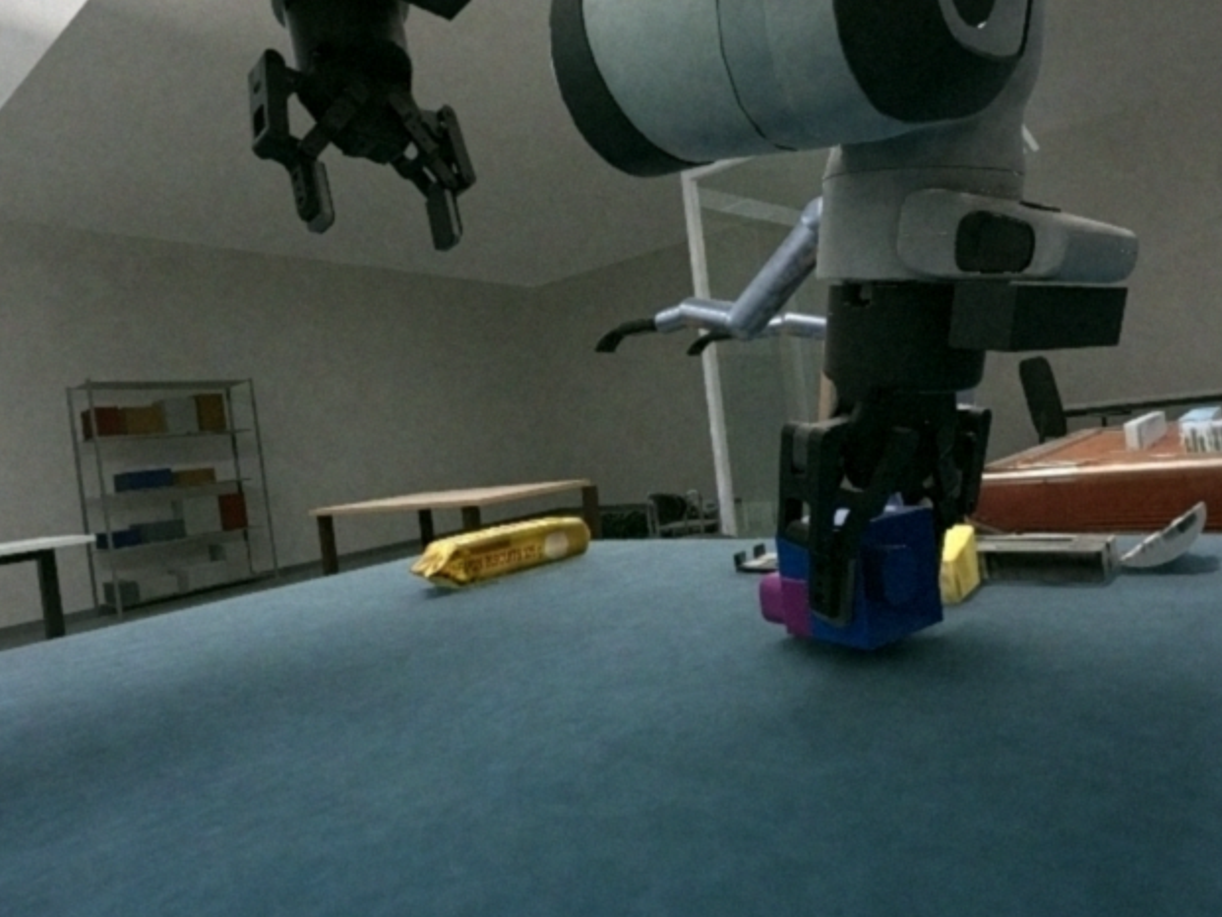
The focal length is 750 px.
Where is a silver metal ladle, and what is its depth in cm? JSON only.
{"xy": [1187, 532], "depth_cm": 48.0}
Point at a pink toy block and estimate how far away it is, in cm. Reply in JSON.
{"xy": [790, 609], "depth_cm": 40.9}
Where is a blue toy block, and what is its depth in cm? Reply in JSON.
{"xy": [902, 536], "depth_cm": 41.7}
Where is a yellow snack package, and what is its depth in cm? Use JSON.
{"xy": [563, 542], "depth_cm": 82.3}
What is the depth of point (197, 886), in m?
0.24
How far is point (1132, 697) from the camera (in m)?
0.30
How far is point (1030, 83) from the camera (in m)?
0.32
